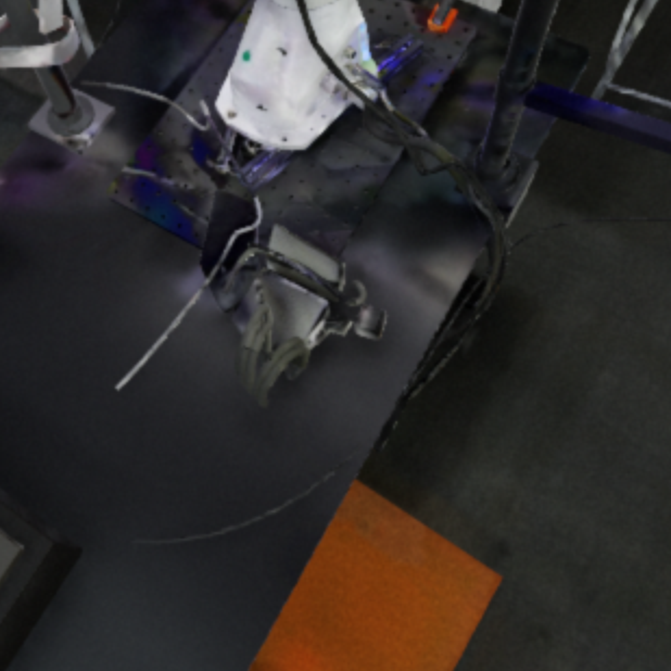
What's the distance to the point at (656,144) from the camera position? Use feet. Format: JSON -> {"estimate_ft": 2.6}
Distance of the point at (502,324) from the lens? Use feet. Format: JSON -> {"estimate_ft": 6.0}
Estimate the true distance between the point at (656,144) and the point at (289,606). Use feet. Format: JSON -> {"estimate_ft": 3.9}
Would the point at (630,654) be more than 10 feet from the camera in this shot? Format: JSON -> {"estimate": false}
Which object lies further away from the lens, the point at (659,567) or the point at (611,38)? Format: JSON -> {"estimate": "point at (611,38)"}
Give me the range from the camera to the point at (244,637). Use feet. Format: JSON -> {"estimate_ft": 2.7}
